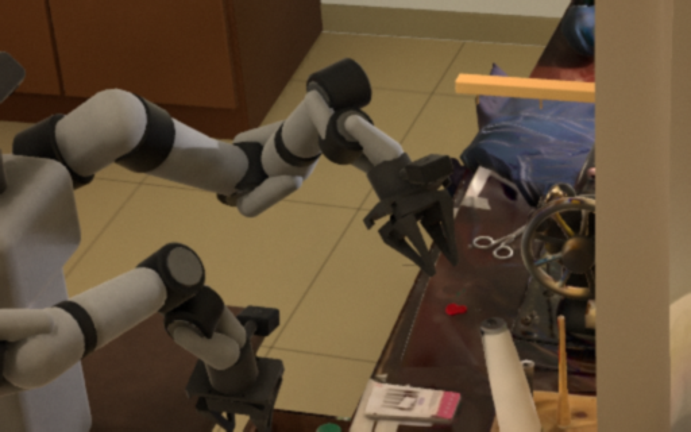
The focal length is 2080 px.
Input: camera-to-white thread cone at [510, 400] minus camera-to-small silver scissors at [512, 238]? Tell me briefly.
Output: Around -1.2 feet, I think.
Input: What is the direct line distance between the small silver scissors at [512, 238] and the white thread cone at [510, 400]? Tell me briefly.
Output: I get 1.3 feet.
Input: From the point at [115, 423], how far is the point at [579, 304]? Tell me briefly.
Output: 2.7 feet
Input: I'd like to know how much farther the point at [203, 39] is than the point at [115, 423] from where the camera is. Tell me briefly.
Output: Around 4.5 feet deeper.
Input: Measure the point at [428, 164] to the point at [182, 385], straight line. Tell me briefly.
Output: Around 2.6 feet, point to point.
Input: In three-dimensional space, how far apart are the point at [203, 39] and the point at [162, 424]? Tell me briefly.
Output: ~5.1 feet
